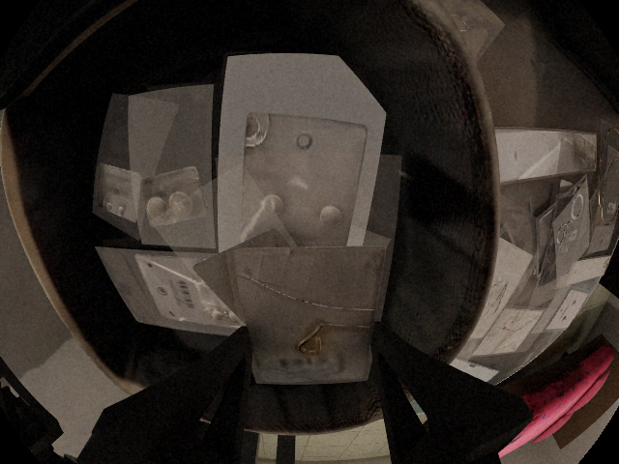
What's the left-right, up-down, front-back correction to get the jaws on the long white card located at (x=539, y=151) (mm)?
Right 155 mm; up 95 mm; forward 36 mm

Sideways move to line up with the small stud packet located at (x=117, y=193), please. I need it in mm.
Left 116 mm

How far does the TCP still need to travel forward to reach the level of the small stud packet located at (x=117, y=193) (mm)?
35 mm

